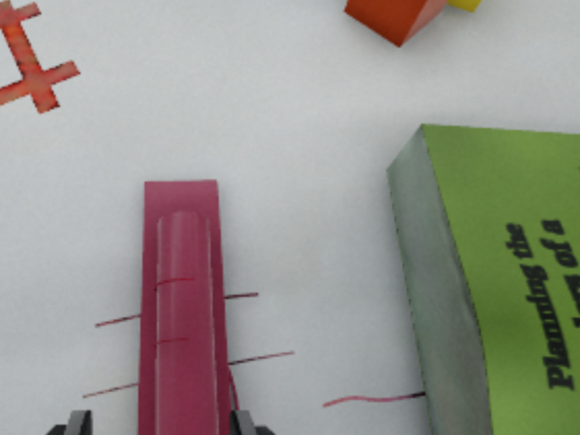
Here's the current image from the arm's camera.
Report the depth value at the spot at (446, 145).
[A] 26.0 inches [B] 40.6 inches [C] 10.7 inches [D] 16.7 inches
[C]
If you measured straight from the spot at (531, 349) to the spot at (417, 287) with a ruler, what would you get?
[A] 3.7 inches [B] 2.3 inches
[B]
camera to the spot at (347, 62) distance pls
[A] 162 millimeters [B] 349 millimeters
[B]
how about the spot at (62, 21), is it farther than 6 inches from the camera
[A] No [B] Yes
[B]
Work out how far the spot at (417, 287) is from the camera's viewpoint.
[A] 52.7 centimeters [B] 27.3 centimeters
[B]
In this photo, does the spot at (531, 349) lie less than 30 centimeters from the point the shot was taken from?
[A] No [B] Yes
[B]
